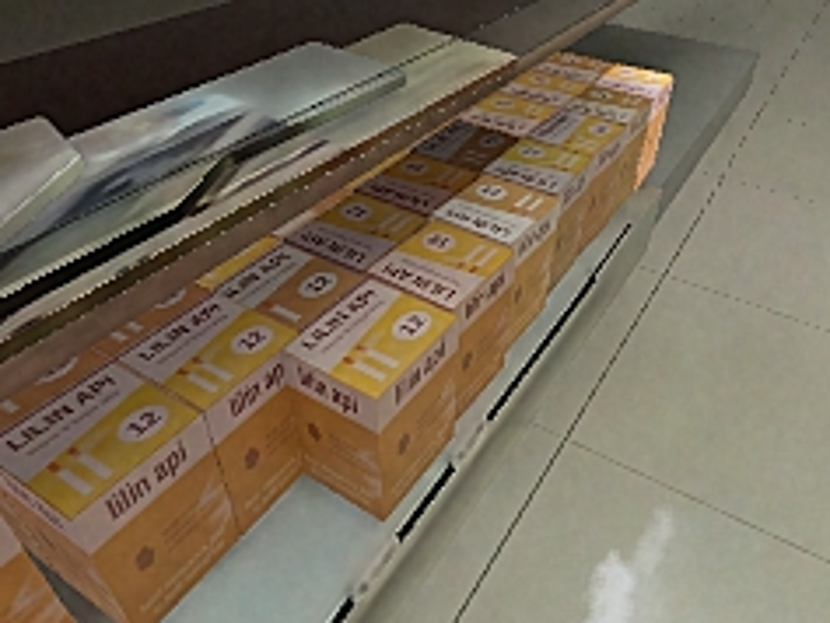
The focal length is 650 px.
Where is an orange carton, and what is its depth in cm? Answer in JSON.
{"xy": [390, 428], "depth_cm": 49.2}
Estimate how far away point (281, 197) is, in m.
0.385
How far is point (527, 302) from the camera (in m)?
0.718
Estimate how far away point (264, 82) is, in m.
0.473
